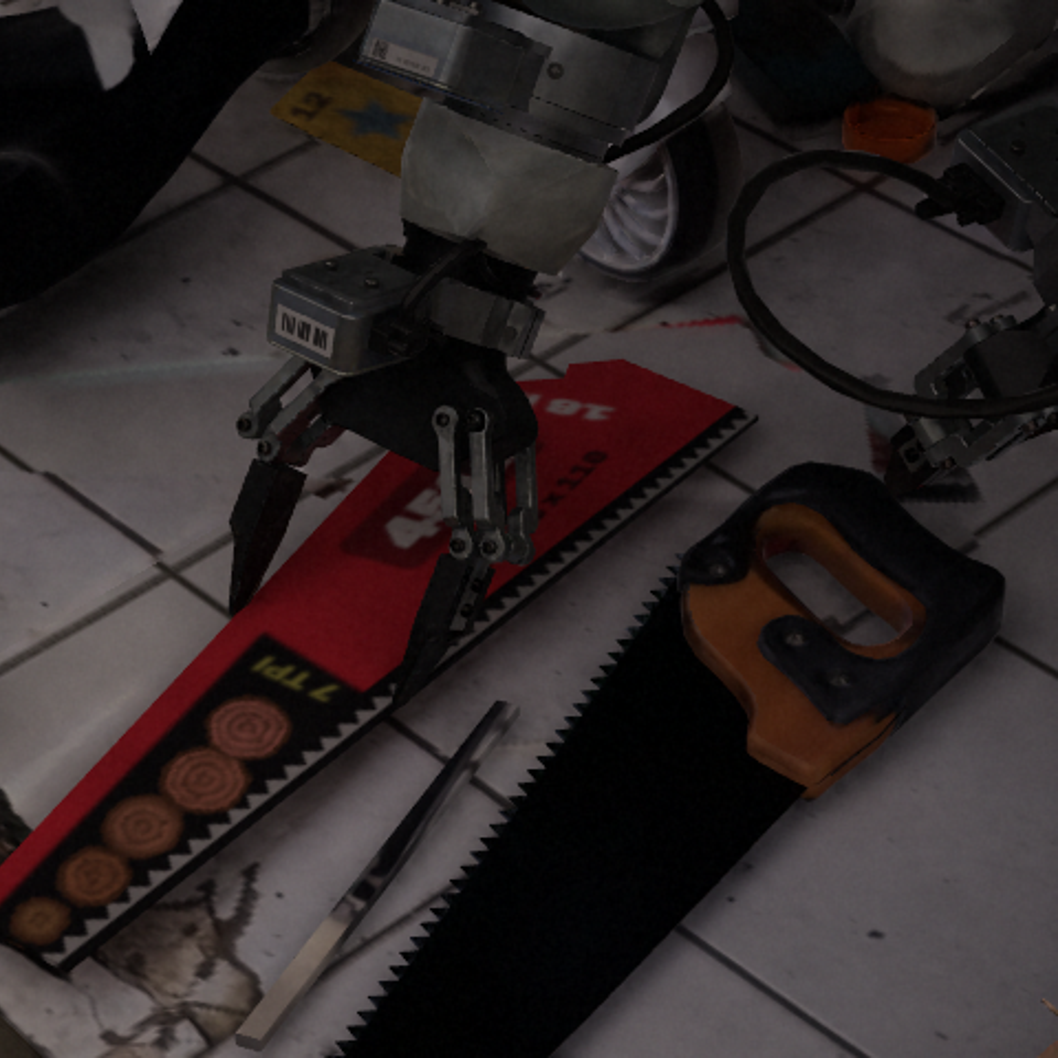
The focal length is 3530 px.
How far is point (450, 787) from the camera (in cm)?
127.9
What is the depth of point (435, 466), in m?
1.279
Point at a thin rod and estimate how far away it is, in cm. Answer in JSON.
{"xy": [272, 1006], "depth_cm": 119.8}
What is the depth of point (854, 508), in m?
1.360
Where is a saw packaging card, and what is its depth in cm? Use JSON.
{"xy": [267, 662], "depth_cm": 131.5}
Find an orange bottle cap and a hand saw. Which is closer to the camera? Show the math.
Orange bottle cap: pixel (913, 139), depth ~ 158.9 cm
Hand saw: pixel (602, 845), depth ~ 124.7 cm
Compare the depths: 124.7 < 158.9
Closer: hand saw
